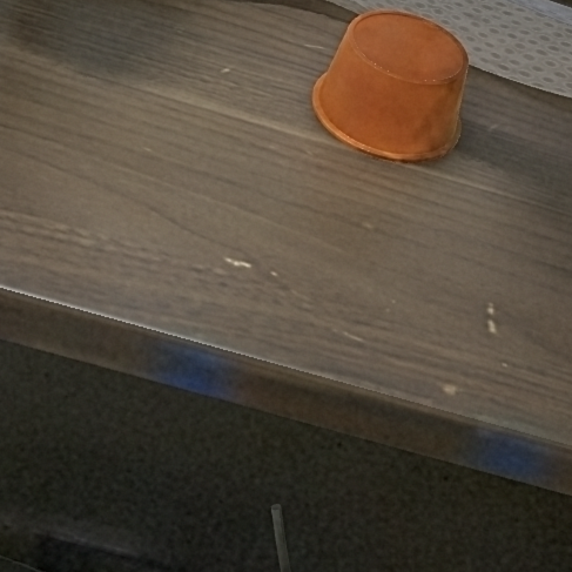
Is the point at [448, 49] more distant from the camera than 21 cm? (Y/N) Y
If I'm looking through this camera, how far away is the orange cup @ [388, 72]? 32.7 cm
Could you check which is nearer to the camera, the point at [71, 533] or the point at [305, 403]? the point at [305, 403]
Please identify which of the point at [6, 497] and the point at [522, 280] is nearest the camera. the point at [522, 280]
